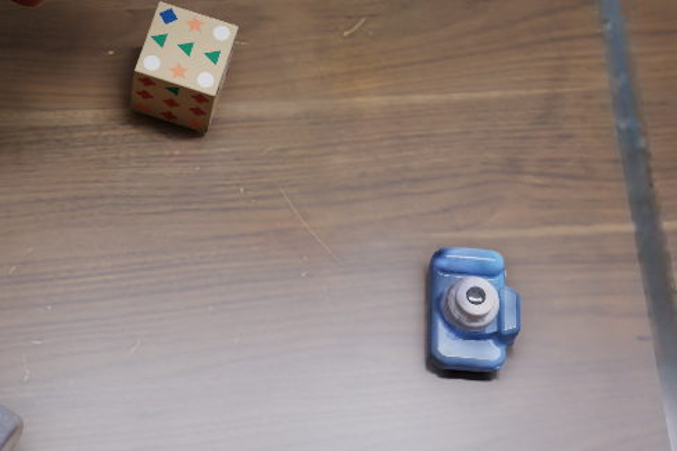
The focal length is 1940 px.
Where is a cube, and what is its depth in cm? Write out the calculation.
Location: (181, 47)
Opposite edges: (165, 119), (200, 14)
Size in the image = sqrt((200 - 165)^2 + (119 - 14)^2) = 111 px
Actual size: about 7.7 cm
Depth = focal length * actual size / size in the image = 1940 * 7.7 / 111 = 134.6 cm
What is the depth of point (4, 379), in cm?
126.9
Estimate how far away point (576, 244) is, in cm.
134.8
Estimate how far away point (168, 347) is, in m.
1.289
